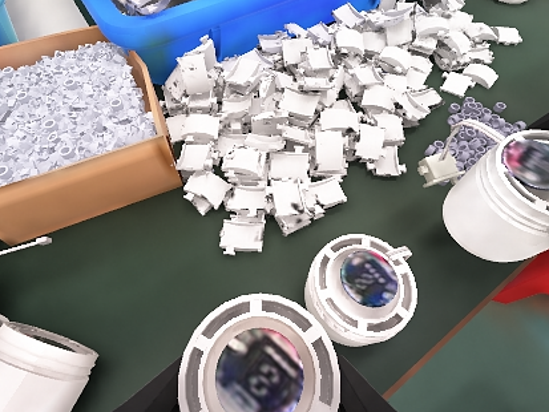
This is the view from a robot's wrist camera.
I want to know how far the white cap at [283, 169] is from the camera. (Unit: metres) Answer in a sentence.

Along the camera's viewing axis, the white cap at [283, 169] is 0.233 m out.

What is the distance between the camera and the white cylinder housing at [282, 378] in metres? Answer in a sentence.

In camera coordinates, the white cylinder housing at [282, 378] has a depth of 0.092 m.

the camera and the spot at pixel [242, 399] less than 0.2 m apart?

Yep.

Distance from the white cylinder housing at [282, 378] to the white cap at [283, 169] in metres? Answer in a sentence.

A straight line from the white cap at [283, 169] to the white cylinder housing at [282, 378] would be 0.164 m long.

